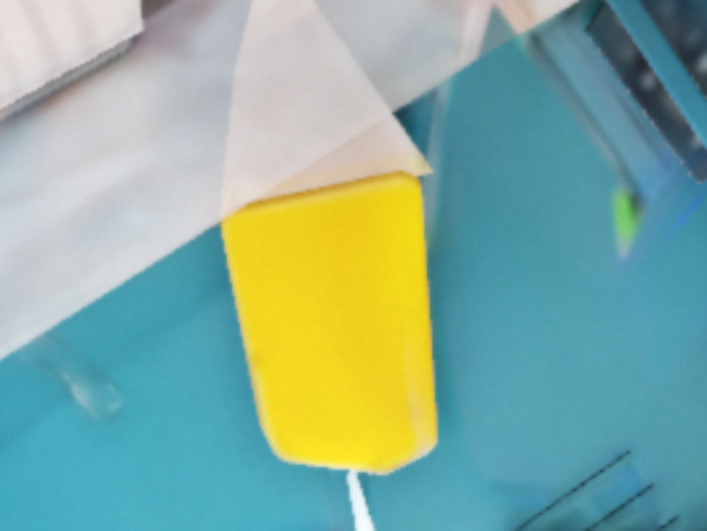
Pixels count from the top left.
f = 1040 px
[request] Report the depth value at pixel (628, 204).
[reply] 0.150 m
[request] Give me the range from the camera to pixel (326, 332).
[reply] 0.152 m
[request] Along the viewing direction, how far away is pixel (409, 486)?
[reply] 0.161 m
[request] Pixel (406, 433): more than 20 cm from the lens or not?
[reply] no
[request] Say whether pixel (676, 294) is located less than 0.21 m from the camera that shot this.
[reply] yes
